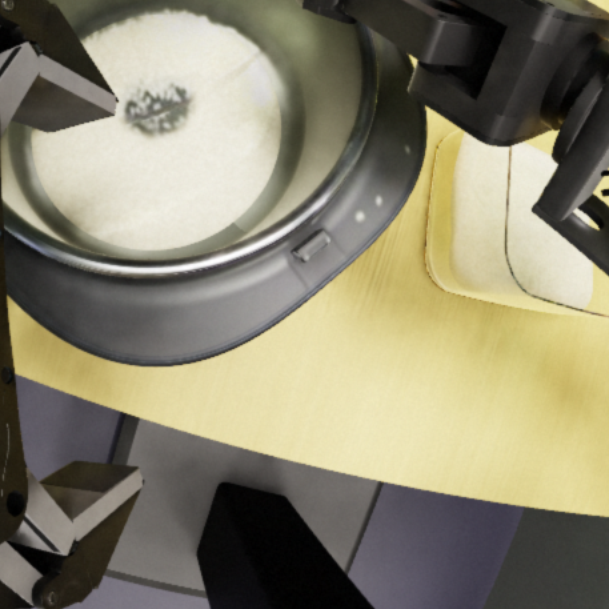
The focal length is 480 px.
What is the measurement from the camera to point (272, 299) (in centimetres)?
21.5

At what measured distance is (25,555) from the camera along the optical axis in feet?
0.331

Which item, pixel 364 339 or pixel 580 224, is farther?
pixel 364 339

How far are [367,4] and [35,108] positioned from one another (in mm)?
117

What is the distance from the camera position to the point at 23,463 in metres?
0.073

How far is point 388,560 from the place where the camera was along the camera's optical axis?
1.246 metres

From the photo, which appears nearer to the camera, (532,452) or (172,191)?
(172,191)

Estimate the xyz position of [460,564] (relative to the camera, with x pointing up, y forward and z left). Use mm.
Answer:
(-829, 1330, -486)

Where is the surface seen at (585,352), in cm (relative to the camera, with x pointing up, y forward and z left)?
(-5.4, 49.2, -32.4)

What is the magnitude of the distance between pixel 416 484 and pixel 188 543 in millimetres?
626

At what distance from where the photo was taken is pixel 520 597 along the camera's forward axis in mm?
1252

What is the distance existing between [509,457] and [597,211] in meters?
0.361

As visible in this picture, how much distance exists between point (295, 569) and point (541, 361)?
1.372ft

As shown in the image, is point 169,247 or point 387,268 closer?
point 169,247

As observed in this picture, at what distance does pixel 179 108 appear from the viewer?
0.935 feet

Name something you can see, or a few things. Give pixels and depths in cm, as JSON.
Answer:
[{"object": "clear plastic container", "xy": [481, 173], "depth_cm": 33.7}]

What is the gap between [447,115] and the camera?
0.511ft

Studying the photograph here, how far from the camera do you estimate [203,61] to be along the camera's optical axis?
0.288m
